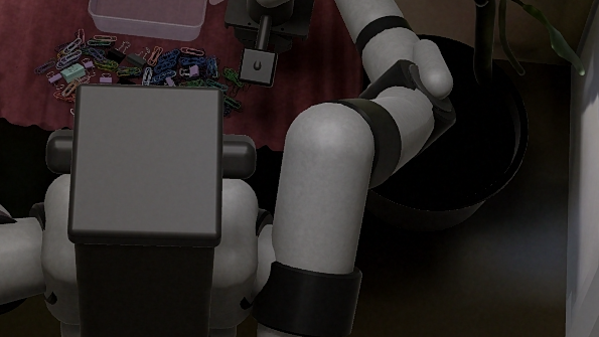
**Question:** If I'm looking through this camera, how far away is the spot at pixel (368, 49) (m)? Round it.
**Answer:** 2.2 meters

**Question:** Depth estimate for the spot at pixel (132, 310), please. Measure in m. Round it.
**Answer:** 1.5 meters

**Question:** Which sits closer to the camera, the spot at pixel (393, 216) or the spot at pixel (162, 121), in this frame?
**Answer:** the spot at pixel (162, 121)

**Question:** For this image, determine the depth of the spot at pixel (290, 317). Measure in m. Round it.
**Answer:** 1.8 meters

